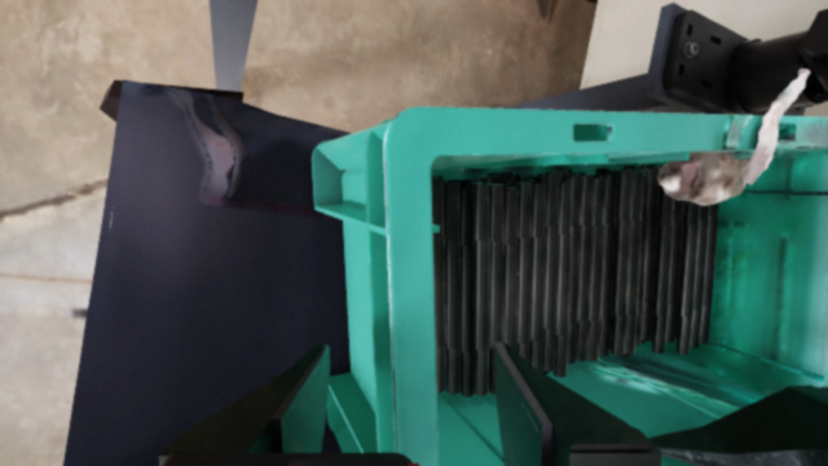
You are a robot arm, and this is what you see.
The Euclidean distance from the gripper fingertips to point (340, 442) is 15.0 cm.
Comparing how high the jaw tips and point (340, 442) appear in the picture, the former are higher.
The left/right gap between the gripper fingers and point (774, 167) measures 24.6 cm right.
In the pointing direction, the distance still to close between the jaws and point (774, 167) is 13.1 cm.
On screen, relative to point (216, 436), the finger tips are higher.
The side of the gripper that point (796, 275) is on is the right.
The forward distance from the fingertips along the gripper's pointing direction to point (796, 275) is 11.7 cm.
